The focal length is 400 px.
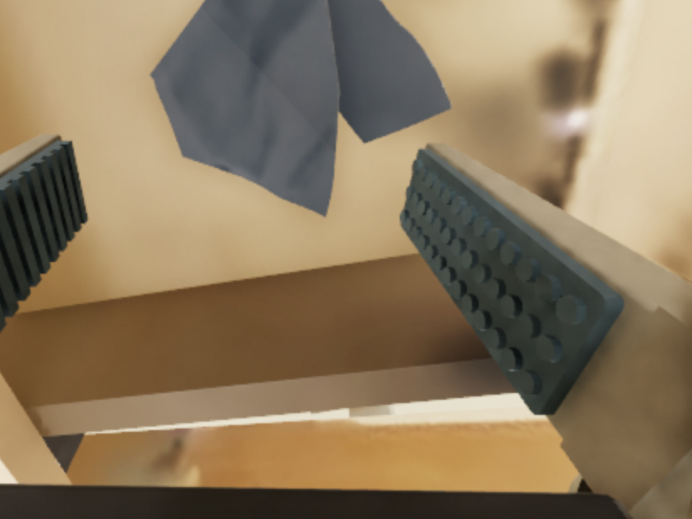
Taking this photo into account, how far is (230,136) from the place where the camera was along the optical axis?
144mm

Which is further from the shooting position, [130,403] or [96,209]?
[96,209]

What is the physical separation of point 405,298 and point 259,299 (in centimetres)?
6.1

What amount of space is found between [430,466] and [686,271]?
127 mm

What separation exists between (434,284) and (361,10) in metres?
0.103

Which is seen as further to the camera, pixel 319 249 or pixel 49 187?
pixel 319 249

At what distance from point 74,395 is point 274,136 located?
0.122 meters

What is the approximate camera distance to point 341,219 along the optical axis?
177 mm

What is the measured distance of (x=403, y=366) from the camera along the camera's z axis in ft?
0.451

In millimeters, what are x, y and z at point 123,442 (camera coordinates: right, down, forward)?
(-134, 109, 212)

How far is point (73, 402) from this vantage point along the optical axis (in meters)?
0.125

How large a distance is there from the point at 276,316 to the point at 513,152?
0.113 meters

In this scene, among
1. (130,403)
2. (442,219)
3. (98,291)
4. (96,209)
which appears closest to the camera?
(442,219)

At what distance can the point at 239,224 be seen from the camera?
0.170m

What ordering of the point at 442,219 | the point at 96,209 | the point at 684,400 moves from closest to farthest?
the point at 684,400 < the point at 442,219 < the point at 96,209

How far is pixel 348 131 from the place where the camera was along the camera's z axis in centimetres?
15.9

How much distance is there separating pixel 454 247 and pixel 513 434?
0.620 feet

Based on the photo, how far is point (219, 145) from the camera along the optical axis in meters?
0.144

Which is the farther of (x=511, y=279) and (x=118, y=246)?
(x=118, y=246)

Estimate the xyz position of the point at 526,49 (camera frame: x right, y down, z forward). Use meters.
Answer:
(0.058, -0.073, 0.157)

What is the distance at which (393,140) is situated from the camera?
164 millimetres

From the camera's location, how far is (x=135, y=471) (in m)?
0.195

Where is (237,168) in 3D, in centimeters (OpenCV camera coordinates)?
(-4.4, -3.6, 15.0)
